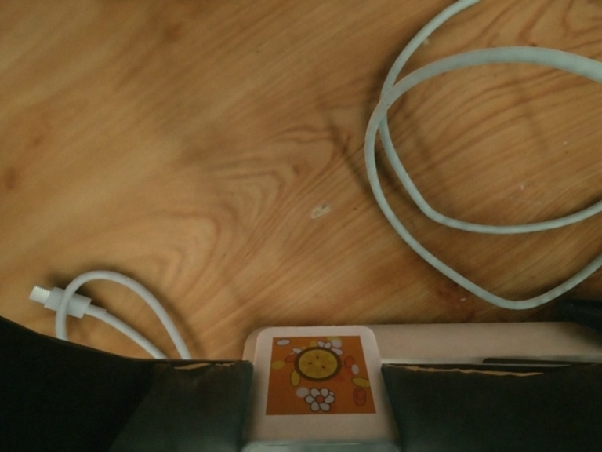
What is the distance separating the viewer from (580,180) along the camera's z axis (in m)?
0.163

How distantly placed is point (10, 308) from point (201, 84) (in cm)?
14.1

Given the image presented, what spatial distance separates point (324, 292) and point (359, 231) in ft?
0.112

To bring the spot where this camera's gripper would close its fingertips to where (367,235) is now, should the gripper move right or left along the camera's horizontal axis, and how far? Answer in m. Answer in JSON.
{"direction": "right", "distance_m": 0.027}

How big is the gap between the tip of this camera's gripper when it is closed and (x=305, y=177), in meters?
0.088

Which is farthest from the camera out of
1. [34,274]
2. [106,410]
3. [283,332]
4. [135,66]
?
[34,274]

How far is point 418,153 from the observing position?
15.8cm

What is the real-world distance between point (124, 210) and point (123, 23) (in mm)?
77

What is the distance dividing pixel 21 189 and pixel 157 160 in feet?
0.204

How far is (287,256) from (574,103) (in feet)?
0.471

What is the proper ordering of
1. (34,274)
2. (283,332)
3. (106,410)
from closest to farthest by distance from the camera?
(106,410) < (283,332) < (34,274)

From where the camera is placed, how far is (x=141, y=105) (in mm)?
150

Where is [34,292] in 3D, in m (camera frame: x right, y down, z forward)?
(-0.117, 0.029, 0.155)

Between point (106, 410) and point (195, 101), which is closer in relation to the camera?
point (106, 410)

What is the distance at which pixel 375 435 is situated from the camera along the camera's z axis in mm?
68

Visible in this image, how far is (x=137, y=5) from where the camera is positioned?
141 mm

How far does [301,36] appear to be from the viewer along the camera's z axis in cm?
14.5

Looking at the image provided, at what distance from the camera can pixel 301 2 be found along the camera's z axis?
14.2 cm

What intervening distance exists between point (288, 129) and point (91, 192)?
0.302 ft

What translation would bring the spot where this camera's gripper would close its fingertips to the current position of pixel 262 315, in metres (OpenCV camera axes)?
(-0.023, 0.014, 0.087)

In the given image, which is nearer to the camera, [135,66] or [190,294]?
[135,66]

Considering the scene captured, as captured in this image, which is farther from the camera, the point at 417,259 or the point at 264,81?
the point at 417,259

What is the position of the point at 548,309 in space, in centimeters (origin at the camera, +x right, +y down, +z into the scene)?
(12.4, 4.2, 17.8)

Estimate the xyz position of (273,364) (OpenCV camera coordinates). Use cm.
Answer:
(-0.6, 3.3, 8.4)

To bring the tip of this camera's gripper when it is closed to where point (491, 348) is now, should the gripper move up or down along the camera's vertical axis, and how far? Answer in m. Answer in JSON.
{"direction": "down", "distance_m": 0.023}

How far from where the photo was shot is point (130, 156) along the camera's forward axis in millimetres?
155

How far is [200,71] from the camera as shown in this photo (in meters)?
0.148
